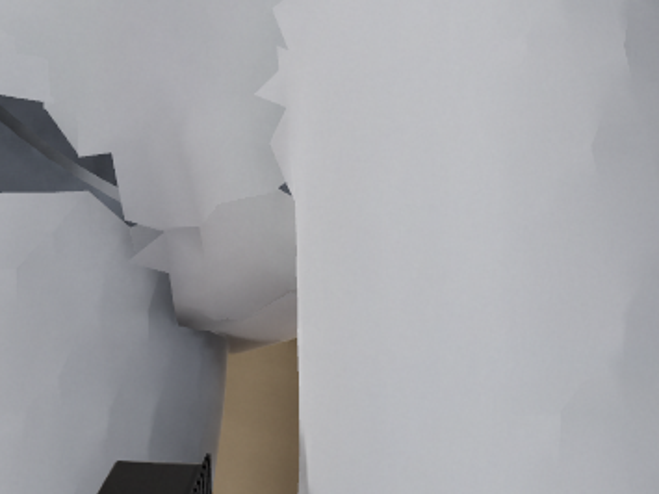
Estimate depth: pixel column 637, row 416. 9.7cm.
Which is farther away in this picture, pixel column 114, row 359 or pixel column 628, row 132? Pixel column 114, row 359.
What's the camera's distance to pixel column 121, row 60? 17.5cm.
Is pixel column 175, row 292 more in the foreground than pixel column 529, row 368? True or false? False.
